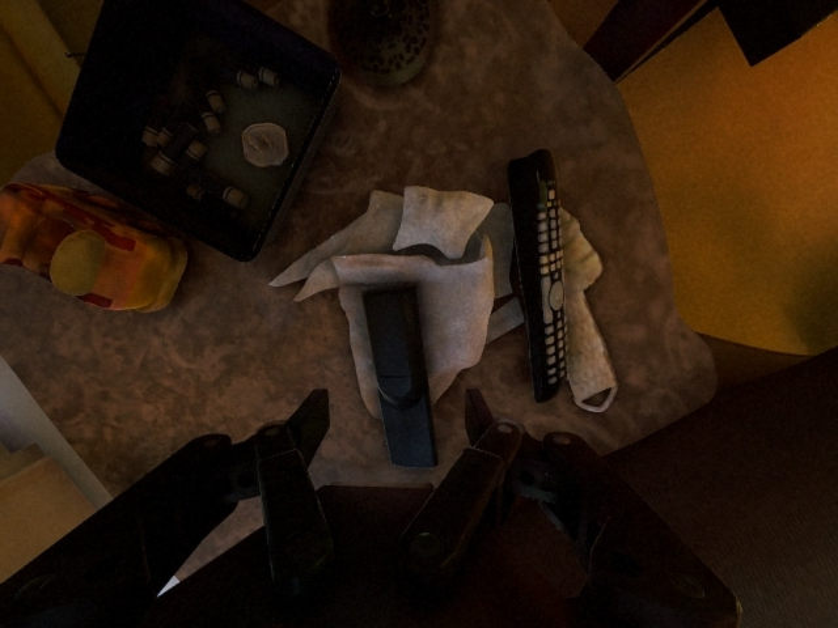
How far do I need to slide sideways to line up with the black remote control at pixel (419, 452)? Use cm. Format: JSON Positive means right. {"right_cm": 1.2}
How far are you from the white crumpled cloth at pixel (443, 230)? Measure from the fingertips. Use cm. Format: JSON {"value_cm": 12.5}
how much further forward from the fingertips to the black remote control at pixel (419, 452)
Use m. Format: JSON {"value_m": 0.127}
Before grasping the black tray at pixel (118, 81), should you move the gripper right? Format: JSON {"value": false}
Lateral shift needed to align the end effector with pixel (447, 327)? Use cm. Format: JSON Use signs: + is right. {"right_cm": 3.5}
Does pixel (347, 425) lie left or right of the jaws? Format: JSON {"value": "left"}
